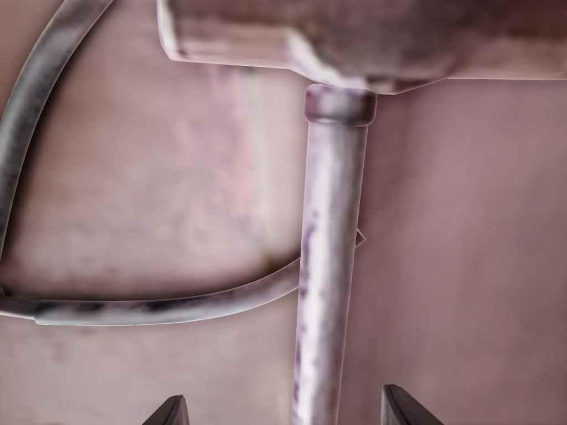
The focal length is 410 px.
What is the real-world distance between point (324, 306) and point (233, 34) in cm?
9.3

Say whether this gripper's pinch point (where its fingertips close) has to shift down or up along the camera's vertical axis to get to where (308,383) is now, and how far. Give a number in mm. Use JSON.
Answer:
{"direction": "down", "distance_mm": 19}

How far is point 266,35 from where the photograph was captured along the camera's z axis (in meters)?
0.11

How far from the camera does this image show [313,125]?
12.8 cm

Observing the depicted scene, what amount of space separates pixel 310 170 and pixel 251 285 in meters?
0.06

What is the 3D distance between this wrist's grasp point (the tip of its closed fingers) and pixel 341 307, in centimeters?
5.9

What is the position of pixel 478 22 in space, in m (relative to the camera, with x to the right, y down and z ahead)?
(0.053, -0.051, 0.111)

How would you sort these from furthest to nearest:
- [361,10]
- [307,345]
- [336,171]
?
[307,345], [336,171], [361,10]

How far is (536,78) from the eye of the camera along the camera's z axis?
12.5 cm

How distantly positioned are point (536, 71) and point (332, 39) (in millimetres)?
62

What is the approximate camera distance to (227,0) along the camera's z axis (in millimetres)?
106

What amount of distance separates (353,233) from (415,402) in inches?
2.52

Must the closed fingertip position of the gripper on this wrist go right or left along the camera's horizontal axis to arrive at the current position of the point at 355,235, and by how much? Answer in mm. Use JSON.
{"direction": "right", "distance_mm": 25}

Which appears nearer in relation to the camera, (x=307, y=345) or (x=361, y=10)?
(x=361, y=10)

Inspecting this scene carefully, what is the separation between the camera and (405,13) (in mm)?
108

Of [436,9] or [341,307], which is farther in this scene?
[341,307]

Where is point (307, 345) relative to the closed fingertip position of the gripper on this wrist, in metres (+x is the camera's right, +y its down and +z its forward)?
(0.009, 0.003, 0.059)

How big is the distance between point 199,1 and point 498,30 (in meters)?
0.08

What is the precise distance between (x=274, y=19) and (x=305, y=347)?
11.1 centimetres

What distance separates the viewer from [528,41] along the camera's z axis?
0.11 m

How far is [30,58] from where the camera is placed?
0.434ft

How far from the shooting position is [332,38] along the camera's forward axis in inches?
4.31

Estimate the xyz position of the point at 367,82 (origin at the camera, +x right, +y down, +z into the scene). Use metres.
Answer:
(0.024, -0.037, 0.116)

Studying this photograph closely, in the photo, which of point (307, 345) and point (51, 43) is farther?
point (307, 345)

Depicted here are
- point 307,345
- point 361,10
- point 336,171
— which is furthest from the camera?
point 307,345

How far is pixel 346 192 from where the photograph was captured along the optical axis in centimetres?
13.1

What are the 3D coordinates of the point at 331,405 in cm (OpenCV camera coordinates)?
(1.9, 7.6, 16.1)
